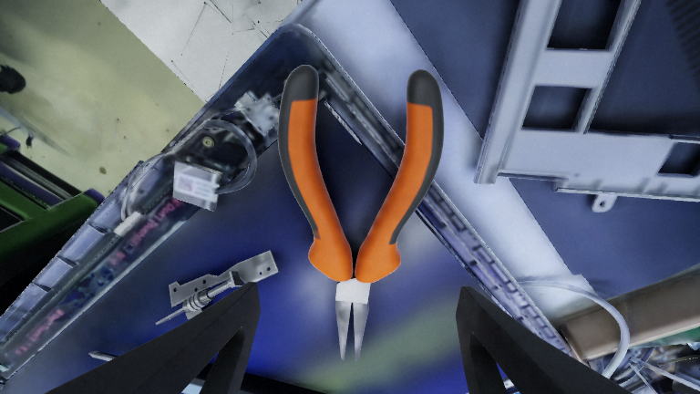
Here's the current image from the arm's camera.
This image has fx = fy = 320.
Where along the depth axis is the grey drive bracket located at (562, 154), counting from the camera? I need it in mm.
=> 146 millimetres.
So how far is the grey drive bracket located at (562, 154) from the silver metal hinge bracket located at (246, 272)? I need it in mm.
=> 168 millimetres.
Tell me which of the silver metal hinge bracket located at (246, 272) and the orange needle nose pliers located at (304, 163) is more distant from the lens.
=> The silver metal hinge bracket.
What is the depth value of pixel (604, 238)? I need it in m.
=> 0.172 metres.
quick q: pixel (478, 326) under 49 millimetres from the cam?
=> No.
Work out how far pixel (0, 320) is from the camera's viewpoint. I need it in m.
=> 0.215 metres.
